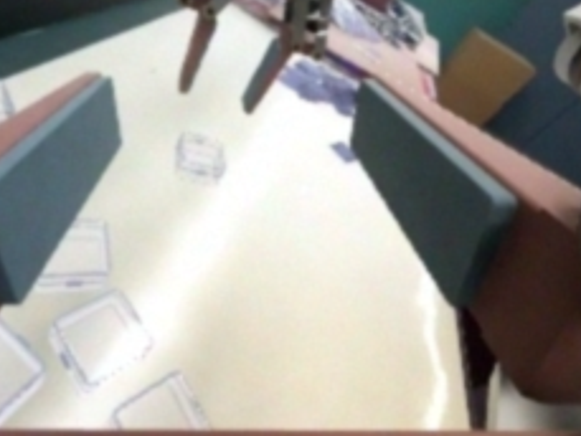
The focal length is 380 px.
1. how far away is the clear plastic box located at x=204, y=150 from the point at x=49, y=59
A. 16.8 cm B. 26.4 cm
A
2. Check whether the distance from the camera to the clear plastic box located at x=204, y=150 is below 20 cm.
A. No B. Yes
A
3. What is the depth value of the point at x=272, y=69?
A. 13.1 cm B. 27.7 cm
B
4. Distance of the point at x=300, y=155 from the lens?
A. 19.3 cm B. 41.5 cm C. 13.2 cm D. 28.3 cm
B
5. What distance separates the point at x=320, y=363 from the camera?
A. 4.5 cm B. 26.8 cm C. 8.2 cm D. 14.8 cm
B
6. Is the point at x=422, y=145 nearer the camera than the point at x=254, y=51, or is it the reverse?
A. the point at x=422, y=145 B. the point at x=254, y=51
A
